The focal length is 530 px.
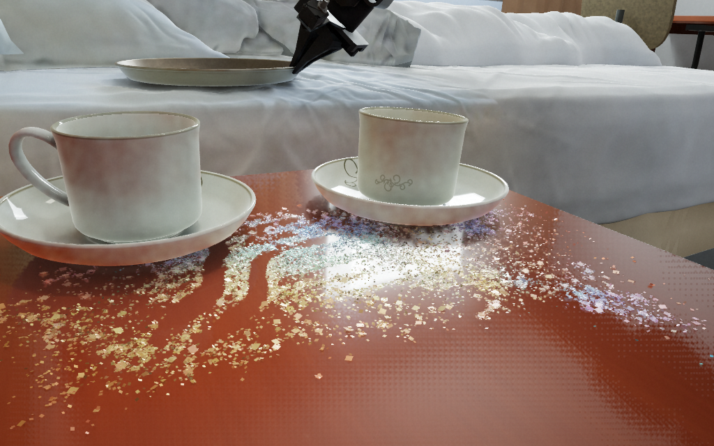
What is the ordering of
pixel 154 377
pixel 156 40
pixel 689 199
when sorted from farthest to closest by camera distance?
pixel 689 199 > pixel 156 40 > pixel 154 377

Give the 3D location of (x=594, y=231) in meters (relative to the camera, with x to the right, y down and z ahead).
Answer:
(0.159, 0.005, 0.353)

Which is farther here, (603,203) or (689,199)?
(689,199)

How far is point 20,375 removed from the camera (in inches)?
7.32

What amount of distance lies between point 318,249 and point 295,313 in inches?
2.86

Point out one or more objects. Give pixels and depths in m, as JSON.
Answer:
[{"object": "white saucer", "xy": [470, 201], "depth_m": 0.368}, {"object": "white cup", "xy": [399, 152], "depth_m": 0.324}]

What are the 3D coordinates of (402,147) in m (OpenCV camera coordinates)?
(0.028, -0.046, 0.323)

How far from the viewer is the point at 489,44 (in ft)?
4.372

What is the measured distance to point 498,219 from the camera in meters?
0.366

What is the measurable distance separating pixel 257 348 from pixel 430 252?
0.131 meters

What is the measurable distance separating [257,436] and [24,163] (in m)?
0.207

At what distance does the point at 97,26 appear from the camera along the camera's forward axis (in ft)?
3.086

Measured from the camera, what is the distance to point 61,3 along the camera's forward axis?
946mm

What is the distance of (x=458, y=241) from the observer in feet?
1.062

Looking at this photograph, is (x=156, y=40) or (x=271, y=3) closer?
(x=156, y=40)

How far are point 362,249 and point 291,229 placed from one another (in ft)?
0.167

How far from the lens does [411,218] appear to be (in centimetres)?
30.8

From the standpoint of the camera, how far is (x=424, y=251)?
30.5 cm
